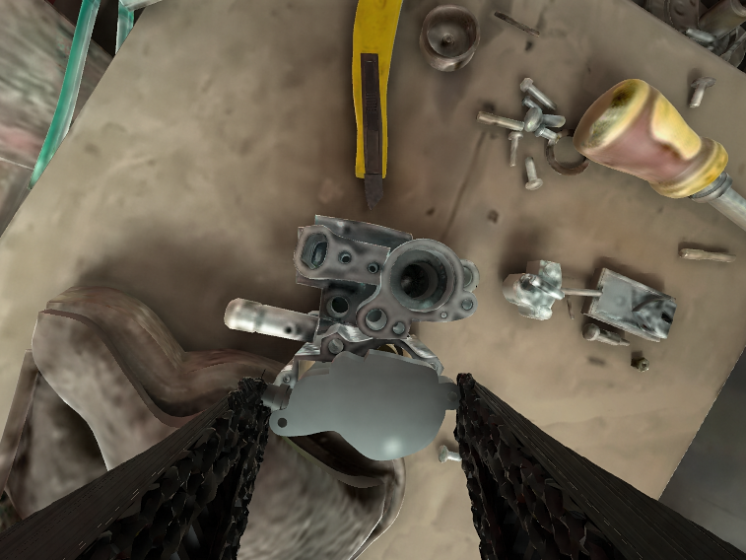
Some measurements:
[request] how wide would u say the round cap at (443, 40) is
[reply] Roughly 2.7cm.
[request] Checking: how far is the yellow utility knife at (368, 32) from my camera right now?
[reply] It's roughly 14.6cm from the lens.
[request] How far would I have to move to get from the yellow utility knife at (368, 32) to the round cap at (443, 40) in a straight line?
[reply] Close to 3.7cm.
